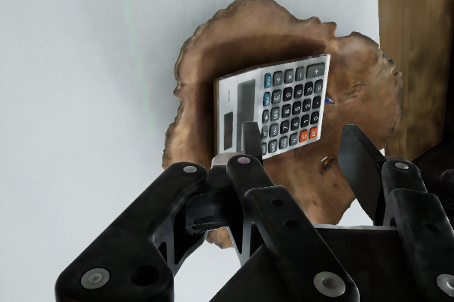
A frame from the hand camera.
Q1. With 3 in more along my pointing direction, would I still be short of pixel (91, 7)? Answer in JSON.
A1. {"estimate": true}

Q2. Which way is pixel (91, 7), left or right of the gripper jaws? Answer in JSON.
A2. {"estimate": "left"}

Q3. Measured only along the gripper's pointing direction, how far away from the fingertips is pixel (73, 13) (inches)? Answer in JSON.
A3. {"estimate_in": 4.7}

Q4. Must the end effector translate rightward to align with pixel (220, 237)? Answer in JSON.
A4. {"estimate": false}

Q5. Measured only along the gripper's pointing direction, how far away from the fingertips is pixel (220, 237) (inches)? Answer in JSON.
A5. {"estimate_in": 4.5}

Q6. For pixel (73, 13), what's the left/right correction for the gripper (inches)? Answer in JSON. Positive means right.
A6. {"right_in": -5.8}

